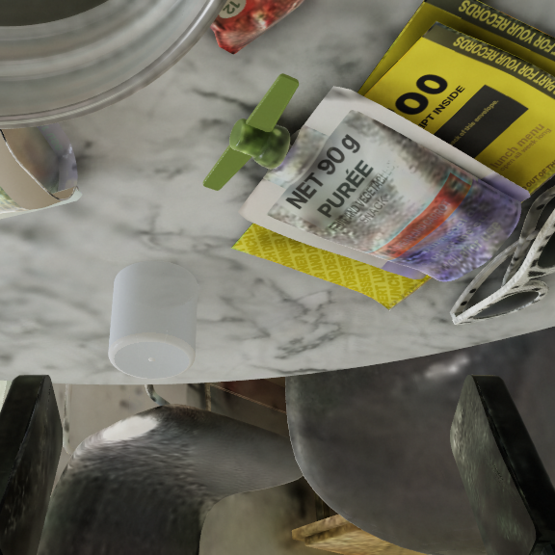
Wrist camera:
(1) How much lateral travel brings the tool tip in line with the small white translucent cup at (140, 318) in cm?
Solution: 5.1 cm left or so.
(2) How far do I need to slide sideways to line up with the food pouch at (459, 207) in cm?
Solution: Approximately 9.3 cm right.
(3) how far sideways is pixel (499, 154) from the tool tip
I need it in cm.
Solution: 11.2 cm right.
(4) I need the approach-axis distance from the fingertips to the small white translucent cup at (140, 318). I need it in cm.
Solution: The small white translucent cup at (140, 318) is 14.0 cm ahead.
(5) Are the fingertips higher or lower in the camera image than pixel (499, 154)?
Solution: The fingertips are lower in the camera image.
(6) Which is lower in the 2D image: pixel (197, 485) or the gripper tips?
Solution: Pixel (197, 485) is lower in the 2D image.
